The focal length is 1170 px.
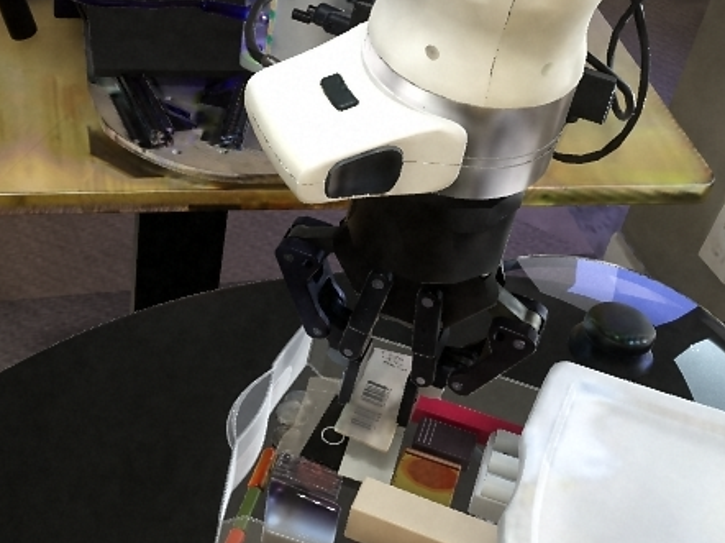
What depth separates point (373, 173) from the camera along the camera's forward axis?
459 mm

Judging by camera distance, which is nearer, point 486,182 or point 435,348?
point 486,182

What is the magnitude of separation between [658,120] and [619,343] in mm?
470

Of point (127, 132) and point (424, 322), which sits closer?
point (424, 322)

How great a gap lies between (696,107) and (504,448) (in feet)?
4.524

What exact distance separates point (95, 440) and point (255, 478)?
0.194 m

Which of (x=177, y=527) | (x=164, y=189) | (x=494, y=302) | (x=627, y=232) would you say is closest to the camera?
(x=494, y=302)

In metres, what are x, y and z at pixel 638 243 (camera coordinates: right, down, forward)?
(0.488, -0.049, 2.098)

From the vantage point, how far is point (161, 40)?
1.111 m

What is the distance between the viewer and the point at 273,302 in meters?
0.896

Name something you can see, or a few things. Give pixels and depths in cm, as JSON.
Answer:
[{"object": "transparent plastic case", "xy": [328, 481], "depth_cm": 62.1}]

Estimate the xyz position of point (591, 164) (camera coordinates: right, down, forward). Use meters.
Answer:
(0.222, -0.104, 1.157)

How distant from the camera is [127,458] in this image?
764mm

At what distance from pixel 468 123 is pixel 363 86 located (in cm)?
4.6

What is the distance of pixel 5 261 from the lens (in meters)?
1.946

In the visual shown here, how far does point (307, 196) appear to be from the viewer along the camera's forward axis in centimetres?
45.3

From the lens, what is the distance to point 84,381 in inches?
31.76

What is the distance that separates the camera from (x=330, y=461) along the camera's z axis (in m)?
0.628
